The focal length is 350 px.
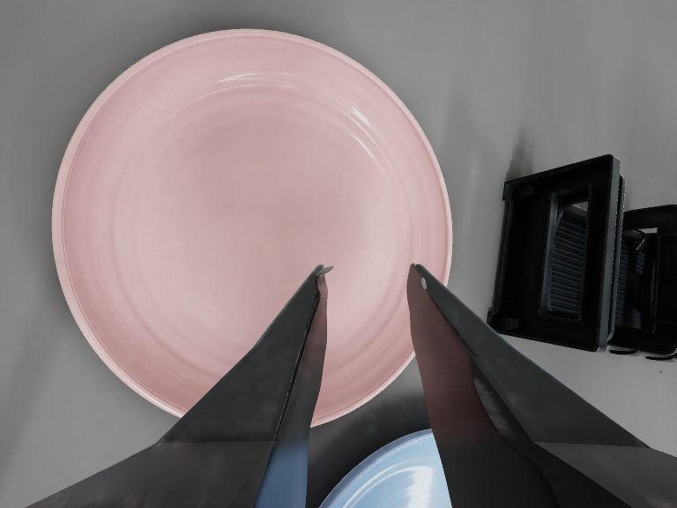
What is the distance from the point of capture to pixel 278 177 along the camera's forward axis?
0.640 feet

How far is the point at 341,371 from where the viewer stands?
20.0 cm

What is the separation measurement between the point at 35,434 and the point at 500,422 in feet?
0.633

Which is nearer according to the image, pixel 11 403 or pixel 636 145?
pixel 11 403

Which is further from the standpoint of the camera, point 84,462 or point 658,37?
point 658,37

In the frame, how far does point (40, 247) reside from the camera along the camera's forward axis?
15.5 centimetres

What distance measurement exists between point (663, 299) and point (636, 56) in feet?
0.928

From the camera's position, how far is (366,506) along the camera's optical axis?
211 millimetres

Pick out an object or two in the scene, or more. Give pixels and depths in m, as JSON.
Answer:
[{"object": "black dish rack", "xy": [546, 277], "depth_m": 0.235}]

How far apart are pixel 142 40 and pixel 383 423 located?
0.844ft

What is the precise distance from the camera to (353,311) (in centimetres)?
21.1

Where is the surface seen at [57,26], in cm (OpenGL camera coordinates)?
(-13.0, 10.6, -16.0)

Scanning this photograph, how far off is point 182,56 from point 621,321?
16.02 inches

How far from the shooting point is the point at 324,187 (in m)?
0.206

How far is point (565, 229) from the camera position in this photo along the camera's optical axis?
298 mm

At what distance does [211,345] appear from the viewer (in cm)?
17.7

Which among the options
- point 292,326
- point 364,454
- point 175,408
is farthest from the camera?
point 364,454

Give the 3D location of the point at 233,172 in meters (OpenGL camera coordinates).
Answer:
(-0.056, 0.044, -0.185)
